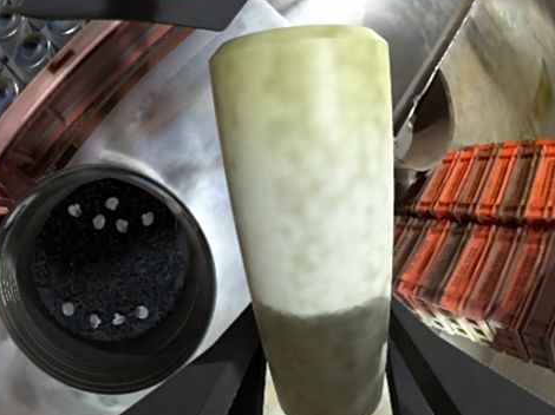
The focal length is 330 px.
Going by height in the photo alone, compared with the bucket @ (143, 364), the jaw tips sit higher.
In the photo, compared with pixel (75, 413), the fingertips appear higher.
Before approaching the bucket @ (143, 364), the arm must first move 7.2 inches left and 8.0 inches down.
